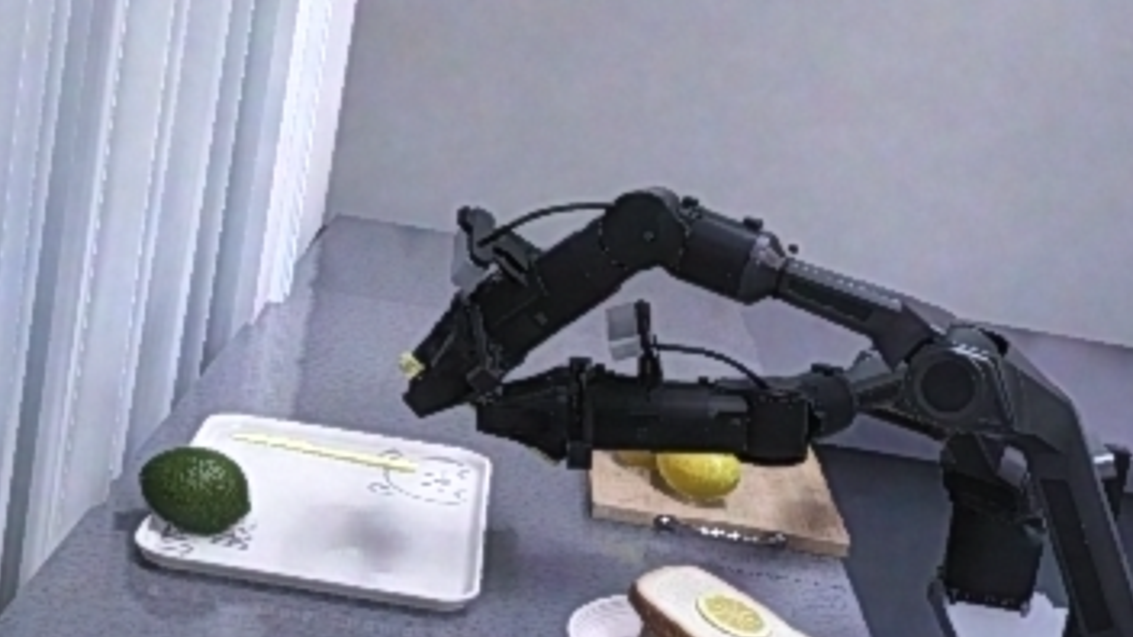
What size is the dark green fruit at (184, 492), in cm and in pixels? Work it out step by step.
Actual span: about 8.2 cm
Edges: (142, 492), (251, 492)
Apparent span = 251 - 142 = 109 px
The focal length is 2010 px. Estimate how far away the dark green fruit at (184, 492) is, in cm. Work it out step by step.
Distance = focal length * actual span / apparent span = 2010 * 8.2 / 109 = 151.2 cm
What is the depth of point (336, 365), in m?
2.113
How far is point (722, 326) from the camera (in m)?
2.608
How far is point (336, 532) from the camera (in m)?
1.619
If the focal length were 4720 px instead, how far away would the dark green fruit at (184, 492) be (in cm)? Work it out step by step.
Distance = focal length * actual span / apparent span = 4720 * 8.2 / 109 = 355.1 cm
